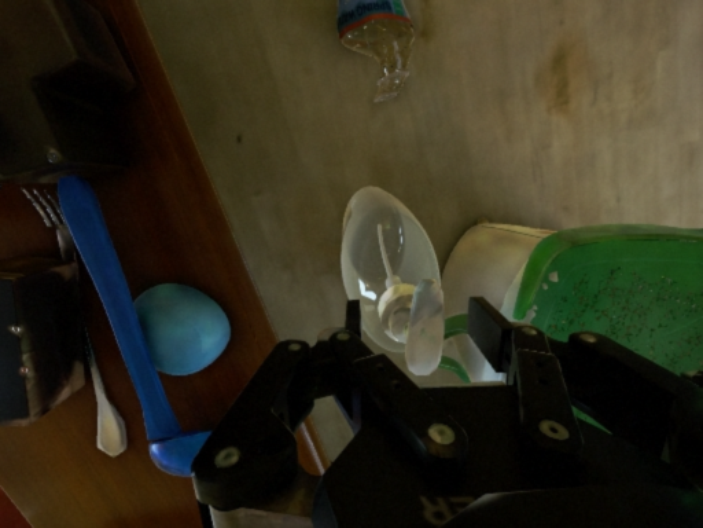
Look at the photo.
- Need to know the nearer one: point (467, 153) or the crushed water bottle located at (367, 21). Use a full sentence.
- Measured from the camera, the closer of point (467, 153) and the crushed water bottle located at (367, 21) is the crushed water bottle located at (367, 21).
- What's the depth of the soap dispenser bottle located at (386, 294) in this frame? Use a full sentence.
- The camera is separated from the soap dispenser bottle located at (386, 294) by 6.9 inches.
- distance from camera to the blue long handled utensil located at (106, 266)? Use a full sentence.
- The blue long handled utensil located at (106, 266) has a depth from the camera of 7.5 inches.
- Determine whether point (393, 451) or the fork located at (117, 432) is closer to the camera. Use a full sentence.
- Looking at point (393, 451) and the fork located at (117, 432), the camera sits closer to point (393, 451).
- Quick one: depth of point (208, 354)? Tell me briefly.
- The range from the camera to point (208, 354) is 8.8 inches.
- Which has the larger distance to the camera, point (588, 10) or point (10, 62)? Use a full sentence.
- As for point (588, 10) and point (10, 62), the farther away is point (588, 10).
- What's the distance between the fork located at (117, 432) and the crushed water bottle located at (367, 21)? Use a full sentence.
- In the real scene, the fork located at (117, 432) and the crushed water bottle located at (367, 21) are separated by 16.1 inches, point to point.
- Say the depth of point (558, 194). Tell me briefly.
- From the lens, point (558, 194) is about 14.7 inches away.
